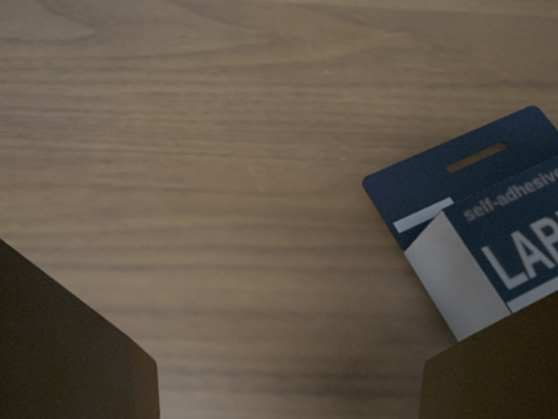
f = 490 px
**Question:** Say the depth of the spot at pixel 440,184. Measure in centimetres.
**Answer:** 17.3 cm

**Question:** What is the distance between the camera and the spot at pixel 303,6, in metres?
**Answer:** 0.208 m

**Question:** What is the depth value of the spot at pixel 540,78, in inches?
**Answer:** 7.8 in

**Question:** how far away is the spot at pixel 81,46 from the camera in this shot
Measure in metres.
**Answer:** 0.194 m

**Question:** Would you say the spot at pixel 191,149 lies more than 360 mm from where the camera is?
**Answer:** No

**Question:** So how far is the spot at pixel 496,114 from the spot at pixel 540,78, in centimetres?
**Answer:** 2.8 cm

